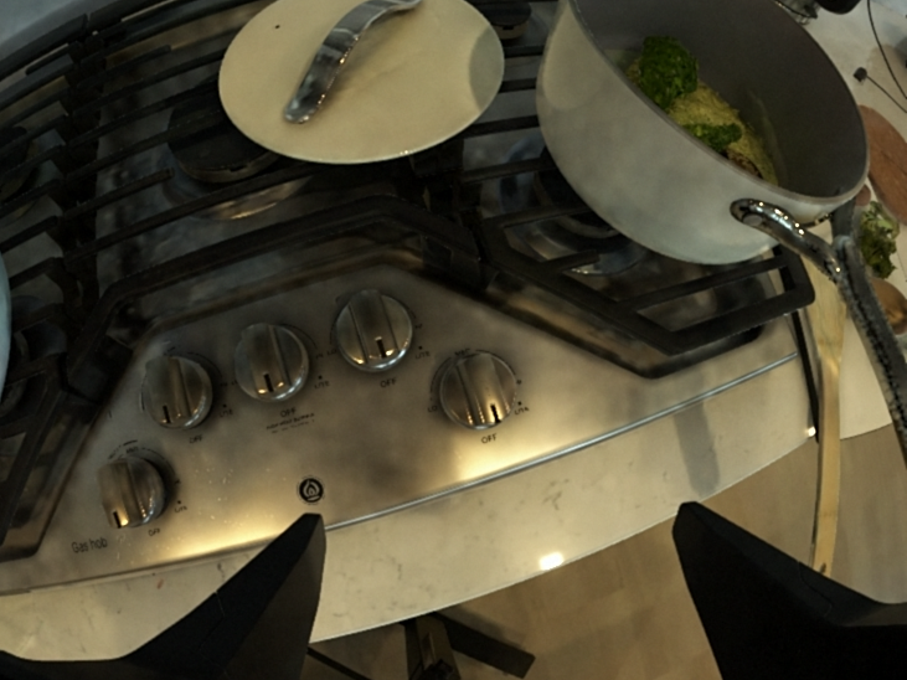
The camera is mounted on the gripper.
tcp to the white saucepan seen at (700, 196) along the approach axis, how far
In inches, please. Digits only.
4.7
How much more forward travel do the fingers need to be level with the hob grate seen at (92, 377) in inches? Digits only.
6.1
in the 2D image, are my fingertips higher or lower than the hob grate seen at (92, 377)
lower
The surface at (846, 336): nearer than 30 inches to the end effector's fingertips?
yes
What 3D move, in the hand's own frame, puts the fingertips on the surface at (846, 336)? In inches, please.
right: 13.7, down: 0.8 and forward: 8.6
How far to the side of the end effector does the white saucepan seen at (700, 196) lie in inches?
right: 4.2
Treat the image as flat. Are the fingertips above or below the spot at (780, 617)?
above
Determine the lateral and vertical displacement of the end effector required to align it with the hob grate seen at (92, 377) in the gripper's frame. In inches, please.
left: 9.4 and down: 1.2
